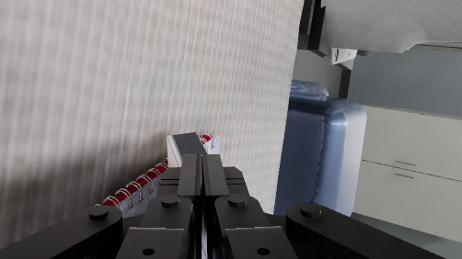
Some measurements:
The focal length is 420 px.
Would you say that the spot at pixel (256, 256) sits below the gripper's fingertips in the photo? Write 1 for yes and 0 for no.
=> 1
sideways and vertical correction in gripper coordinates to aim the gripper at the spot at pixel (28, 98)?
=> 67mm left; 29mm up
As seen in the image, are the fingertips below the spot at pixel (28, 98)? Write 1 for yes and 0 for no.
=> 1
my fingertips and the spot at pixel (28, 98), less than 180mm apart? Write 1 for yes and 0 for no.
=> 1
